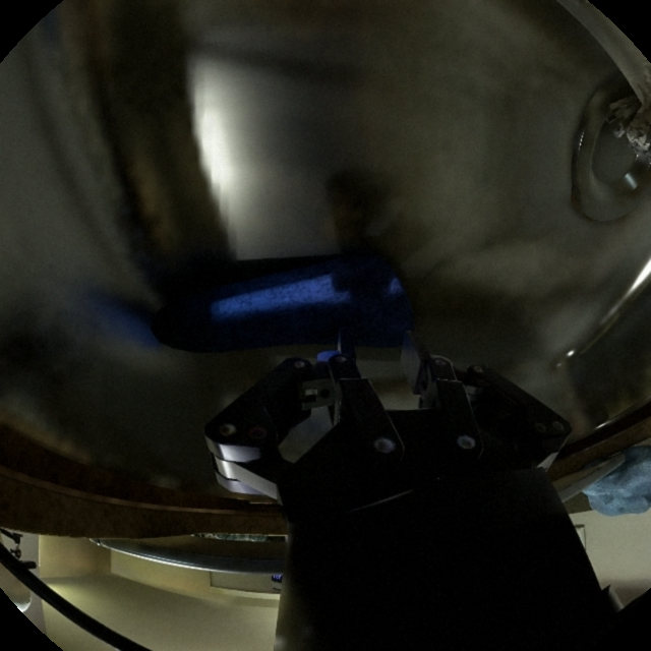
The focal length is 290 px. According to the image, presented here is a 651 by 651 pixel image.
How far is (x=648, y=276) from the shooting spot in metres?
0.15

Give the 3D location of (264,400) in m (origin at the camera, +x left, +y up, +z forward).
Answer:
(0.021, -0.026, 0.097)

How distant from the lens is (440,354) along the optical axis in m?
0.26

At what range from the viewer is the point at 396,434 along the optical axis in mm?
77

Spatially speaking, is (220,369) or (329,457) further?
(220,369)

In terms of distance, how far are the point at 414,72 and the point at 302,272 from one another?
115 millimetres

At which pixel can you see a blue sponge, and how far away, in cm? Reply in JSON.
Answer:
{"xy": [292, 296], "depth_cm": 15.5}

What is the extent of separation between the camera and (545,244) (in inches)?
6.06

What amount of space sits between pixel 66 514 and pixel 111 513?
3.2 cm

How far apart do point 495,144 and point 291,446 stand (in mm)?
281

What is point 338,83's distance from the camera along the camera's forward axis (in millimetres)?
84

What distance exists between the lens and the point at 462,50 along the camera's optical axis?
6.8 cm

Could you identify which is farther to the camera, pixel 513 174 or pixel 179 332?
pixel 179 332

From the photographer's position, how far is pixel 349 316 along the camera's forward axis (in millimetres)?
178

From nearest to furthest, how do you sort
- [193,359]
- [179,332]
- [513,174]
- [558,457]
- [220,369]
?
[513,174], [179,332], [193,359], [220,369], [558,457]

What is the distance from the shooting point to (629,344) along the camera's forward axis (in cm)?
18.4

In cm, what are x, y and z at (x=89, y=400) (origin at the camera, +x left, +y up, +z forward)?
(10.4, -3.3, 9.3)

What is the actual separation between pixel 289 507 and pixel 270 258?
0.13 metres
